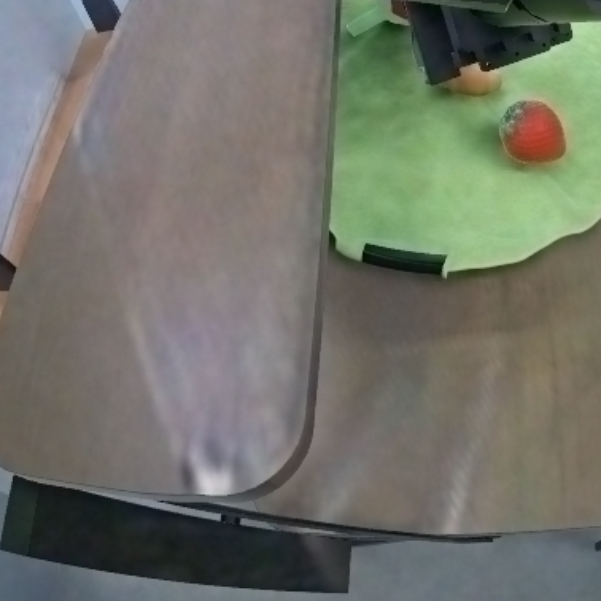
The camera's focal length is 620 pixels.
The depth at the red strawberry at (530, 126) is 0.34 m.
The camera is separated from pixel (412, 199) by 0.38 m.
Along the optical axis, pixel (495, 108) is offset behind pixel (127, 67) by 0.10 m.
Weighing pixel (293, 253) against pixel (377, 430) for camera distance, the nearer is pixel (293, 253).
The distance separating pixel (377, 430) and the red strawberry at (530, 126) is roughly 0.20 m.
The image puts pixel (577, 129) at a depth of 0.38 m.
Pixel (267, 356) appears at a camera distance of 0.22 m.
